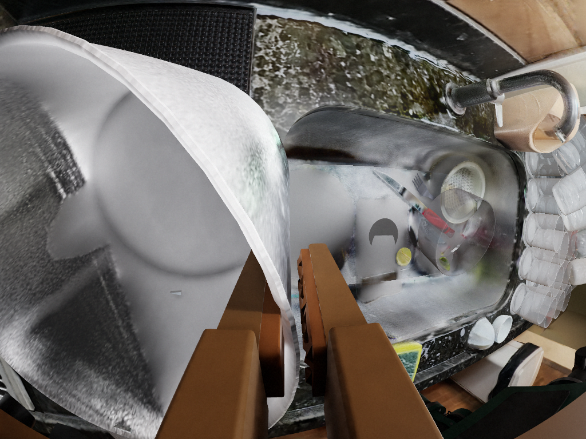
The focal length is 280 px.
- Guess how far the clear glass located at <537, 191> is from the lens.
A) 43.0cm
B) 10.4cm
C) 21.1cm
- A
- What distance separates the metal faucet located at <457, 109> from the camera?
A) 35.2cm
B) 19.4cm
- A
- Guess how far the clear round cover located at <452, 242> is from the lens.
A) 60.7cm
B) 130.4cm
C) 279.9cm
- A
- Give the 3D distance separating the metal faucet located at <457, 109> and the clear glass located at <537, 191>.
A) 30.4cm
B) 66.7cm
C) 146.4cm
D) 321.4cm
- A
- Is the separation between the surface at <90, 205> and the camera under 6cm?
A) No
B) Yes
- A
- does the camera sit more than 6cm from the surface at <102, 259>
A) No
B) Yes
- B
